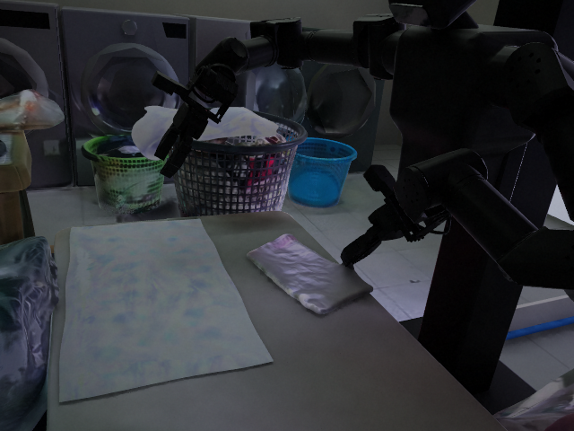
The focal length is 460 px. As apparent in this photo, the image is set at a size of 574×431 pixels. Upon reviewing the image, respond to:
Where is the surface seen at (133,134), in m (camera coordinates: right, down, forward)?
(-0.424, -0.224, 1.281)

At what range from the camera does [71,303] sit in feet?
2.758

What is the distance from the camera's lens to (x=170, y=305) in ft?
2.832

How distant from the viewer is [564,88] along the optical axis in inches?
25.19

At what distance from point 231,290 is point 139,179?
68.60 inches

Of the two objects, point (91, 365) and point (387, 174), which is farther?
point (387, 174)

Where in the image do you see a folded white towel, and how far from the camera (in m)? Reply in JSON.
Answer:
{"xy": [276, 256], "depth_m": 1.073}

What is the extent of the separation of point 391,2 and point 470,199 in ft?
1.391

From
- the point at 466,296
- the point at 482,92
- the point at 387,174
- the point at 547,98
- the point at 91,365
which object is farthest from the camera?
the point at 466,296

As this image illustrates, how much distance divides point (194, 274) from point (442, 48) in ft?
2.144

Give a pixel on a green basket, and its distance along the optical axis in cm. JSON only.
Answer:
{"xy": [117, 205], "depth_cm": 254.6}

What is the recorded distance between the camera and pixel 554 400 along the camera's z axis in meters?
1.038

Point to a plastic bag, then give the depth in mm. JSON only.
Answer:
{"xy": [34, 103], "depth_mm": 1408}

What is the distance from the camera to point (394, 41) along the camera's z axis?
3.356 ft

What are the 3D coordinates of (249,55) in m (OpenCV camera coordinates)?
(-0.092, -0.394, 1.143)

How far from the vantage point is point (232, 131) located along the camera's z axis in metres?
1.329

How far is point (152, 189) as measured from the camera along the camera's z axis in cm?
257.4

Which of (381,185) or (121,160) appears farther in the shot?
(121,160)

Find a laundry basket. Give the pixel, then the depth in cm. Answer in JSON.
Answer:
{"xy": [236, 149], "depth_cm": 124.3}

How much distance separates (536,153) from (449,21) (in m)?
0.389

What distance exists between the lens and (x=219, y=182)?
1.323 m
